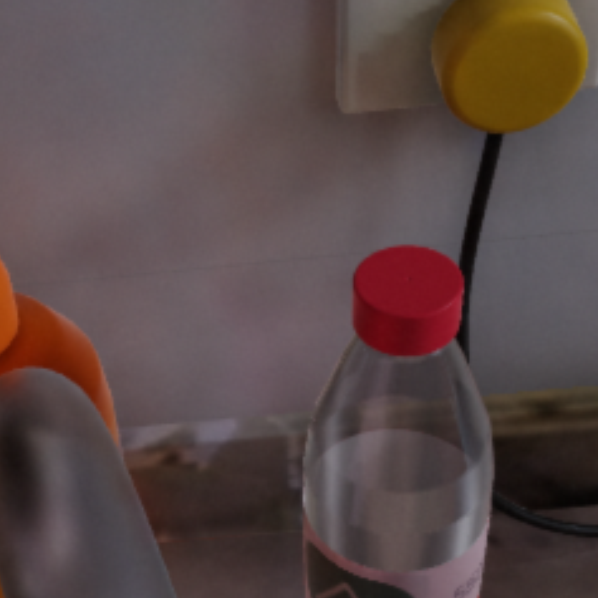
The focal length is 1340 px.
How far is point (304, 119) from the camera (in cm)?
46.3
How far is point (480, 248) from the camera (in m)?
0.508
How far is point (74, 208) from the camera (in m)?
0.488
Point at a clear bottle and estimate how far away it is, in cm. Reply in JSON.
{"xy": [425, 447], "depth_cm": 39.6}
